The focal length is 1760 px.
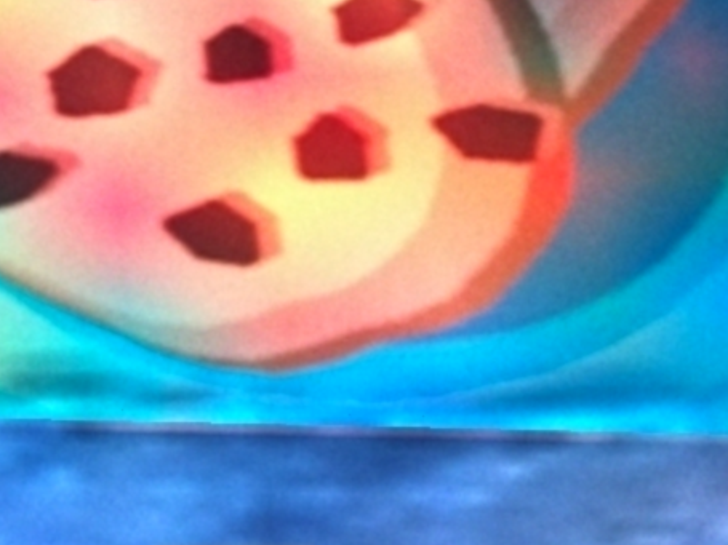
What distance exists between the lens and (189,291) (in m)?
0.142

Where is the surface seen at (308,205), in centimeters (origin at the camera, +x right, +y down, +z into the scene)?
(-0.5, -0.6, 14.7)

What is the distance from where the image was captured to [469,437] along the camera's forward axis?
0.449 ft

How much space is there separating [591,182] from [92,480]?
0.049 metres

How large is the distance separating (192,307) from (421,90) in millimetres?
30

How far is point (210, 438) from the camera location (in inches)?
5.38

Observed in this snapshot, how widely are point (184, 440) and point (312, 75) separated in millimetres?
37

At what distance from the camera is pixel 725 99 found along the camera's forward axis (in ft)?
0.514

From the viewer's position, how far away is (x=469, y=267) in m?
0.145

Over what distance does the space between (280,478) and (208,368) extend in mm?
11

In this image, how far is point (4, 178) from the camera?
0.483ft

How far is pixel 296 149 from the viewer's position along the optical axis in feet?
0.495

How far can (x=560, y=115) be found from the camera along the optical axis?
155 mm

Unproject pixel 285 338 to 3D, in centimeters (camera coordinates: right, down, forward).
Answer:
(-0.6, 0.5, 14.0)

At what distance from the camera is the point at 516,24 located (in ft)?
0.527

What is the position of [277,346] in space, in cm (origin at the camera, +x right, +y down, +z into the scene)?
(-0.7, 0.6, 13.9)
